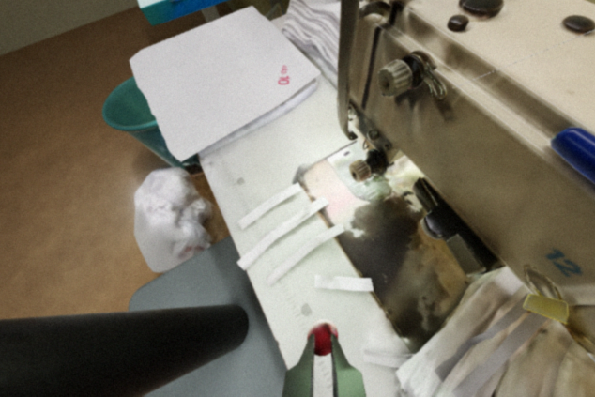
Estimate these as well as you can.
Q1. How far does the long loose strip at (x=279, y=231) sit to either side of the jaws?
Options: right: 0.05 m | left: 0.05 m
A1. left: 0.05 m

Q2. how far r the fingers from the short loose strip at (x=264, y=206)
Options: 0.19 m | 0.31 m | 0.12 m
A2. 0.19 m

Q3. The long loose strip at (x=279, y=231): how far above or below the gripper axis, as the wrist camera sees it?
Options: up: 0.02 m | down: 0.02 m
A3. up: 0.02 m

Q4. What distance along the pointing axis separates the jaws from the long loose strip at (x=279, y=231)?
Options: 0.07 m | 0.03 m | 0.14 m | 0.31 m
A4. 0.14 m

